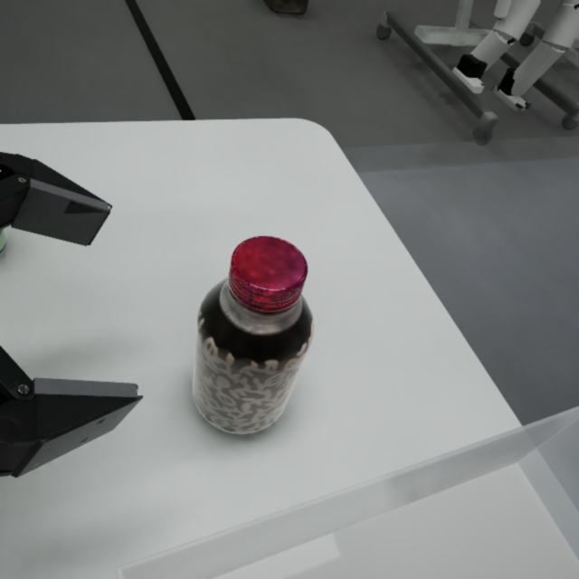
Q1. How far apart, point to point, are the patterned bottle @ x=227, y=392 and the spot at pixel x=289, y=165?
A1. Around 31.6cm.

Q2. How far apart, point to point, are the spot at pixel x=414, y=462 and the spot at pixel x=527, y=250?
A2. Around 169.6cm.

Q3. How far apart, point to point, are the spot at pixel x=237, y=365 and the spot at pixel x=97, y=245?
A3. Around 21.3cm.

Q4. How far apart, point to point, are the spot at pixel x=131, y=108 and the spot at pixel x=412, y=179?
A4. Around 117.9cm.

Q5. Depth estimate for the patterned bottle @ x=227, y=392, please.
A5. Around 26.1cm.

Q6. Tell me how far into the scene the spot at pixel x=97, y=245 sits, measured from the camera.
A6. Around 38.7cm.

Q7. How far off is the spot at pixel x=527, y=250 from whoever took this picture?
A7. Around 177.9cm.

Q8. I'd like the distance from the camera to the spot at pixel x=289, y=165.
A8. Around 50.9cm.

